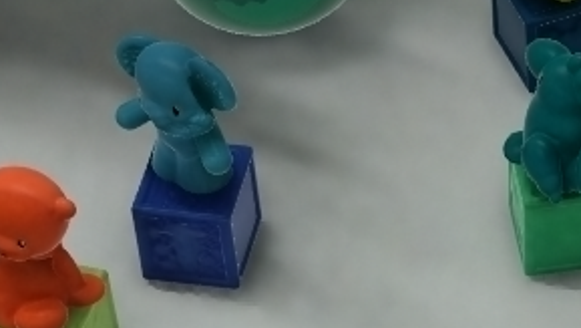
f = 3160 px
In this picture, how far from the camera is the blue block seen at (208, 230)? ~5 ft
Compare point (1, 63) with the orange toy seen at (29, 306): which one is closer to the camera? the orange toy seen at (29, 306)
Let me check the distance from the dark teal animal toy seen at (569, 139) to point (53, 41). ~1 ft
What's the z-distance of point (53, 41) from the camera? ~6 ft
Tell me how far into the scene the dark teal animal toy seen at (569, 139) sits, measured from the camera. ~5 ft
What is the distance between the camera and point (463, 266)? ~5 ft
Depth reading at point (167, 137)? ~5 ft
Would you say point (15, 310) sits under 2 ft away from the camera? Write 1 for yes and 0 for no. 0
